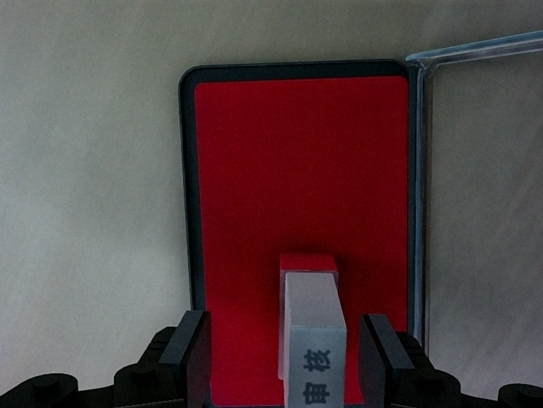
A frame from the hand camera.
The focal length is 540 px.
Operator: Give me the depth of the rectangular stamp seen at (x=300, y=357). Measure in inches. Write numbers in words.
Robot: five inches
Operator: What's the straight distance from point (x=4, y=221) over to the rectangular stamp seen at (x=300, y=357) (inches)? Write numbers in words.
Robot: five inches
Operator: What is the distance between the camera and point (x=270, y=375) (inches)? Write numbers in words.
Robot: eight inches
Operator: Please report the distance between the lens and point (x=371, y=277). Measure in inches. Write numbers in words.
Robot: eight inches
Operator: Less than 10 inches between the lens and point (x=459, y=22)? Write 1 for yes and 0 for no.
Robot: 1
